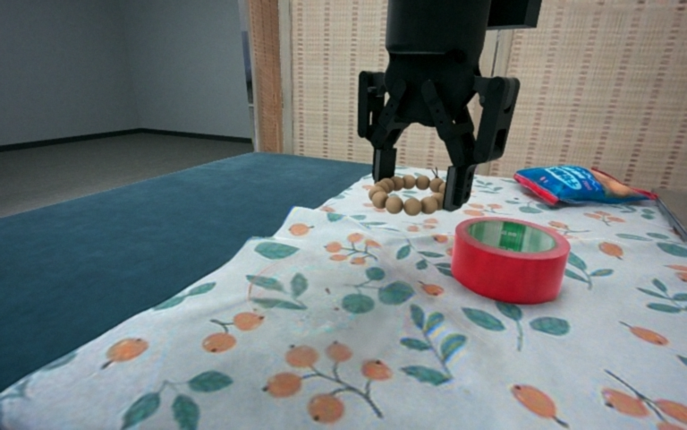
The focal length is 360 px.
Is the wooden bead bracelet near 429,205 more than 600 millimetres from where the picture was taken?
[A] Yes
[B] No
Answer:
B
The red tape roll near 484,248 — depth?
[A] 186 millimetres
[B] 317 millimetres
Answer:
B
Which is nearer in depth, point 631,331 or point 514,151?
[A] point 631,331
[B] point 514,151
Answer:
A
need distance the wooden bead bracelet near 429,205 to the red tape roll near 484,248
[A] 108 millimetres
[B] 71 millimetres
[C] 164 millimetres
Answer:
B
how far away is point 456,150 from point 585,131
[A] 3083 millimetres
[B] 1429 millimetres
[C] 663 millimetres
[D] 307 millimetres
Answer:
C
Judge whether point 456,150 lies more than 350 millimetres away from the camera.
[A] Yes
[B] No
Answer:
B
